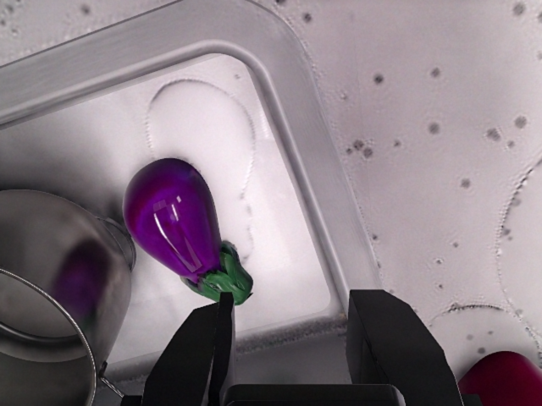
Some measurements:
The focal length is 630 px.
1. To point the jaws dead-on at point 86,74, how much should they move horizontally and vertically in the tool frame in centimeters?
left 6.0 centimetres; up 5.9 centimetres
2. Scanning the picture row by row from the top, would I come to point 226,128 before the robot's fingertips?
yes
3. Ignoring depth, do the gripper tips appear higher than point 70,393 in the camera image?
yes
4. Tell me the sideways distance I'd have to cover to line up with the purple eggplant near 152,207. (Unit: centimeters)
left 5.5 centimetres
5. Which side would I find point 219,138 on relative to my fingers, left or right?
left
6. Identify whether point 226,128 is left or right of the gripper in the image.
left
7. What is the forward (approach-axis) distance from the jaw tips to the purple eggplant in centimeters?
9.1 centimetres
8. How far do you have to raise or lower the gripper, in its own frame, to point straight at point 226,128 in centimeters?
up 1.9 centimetres
